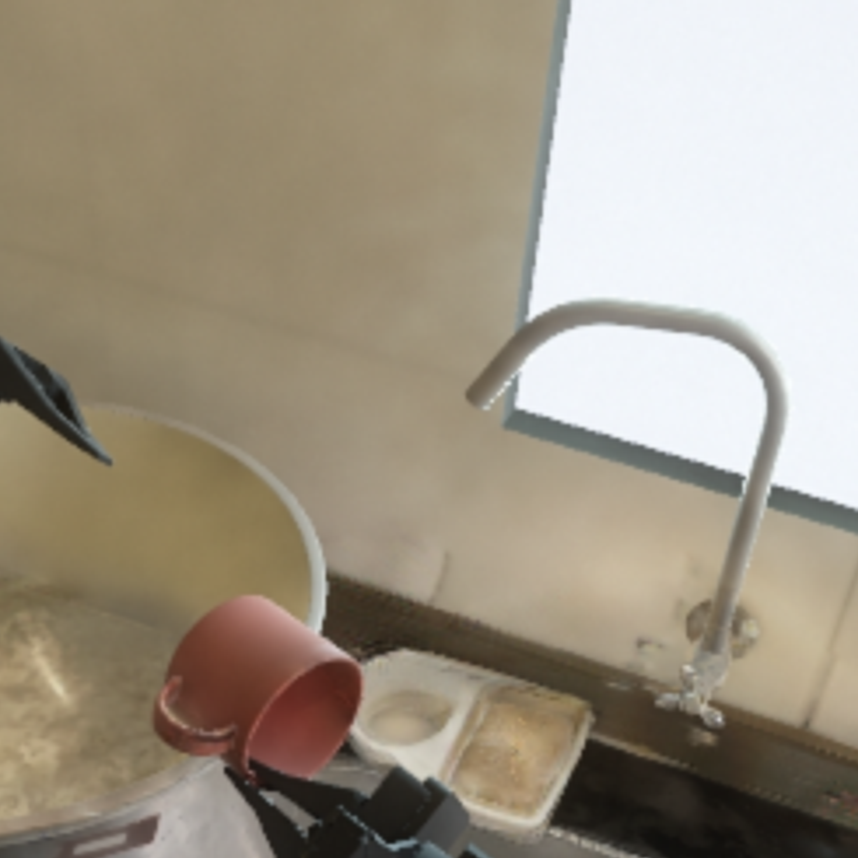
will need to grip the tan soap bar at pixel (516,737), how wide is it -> ~2.5 inches
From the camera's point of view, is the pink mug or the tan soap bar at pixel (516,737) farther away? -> the tan soap bar
